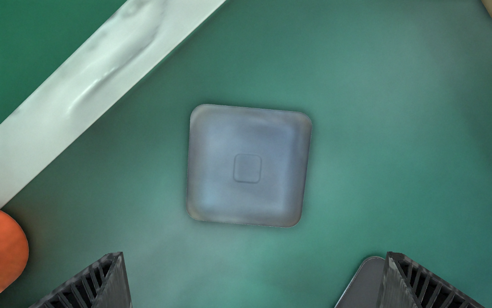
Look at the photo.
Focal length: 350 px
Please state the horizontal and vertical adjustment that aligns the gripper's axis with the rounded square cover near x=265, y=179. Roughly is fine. right 0.01 m, then down 0.02 m
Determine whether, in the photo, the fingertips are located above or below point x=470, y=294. above
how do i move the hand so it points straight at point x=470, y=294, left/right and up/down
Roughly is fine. right 0.15 m, then down 0.10 m
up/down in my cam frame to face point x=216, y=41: up
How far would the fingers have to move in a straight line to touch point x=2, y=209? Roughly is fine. 0.19 m
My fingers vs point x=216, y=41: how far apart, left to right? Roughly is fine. left 0.02 m
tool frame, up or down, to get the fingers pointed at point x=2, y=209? down
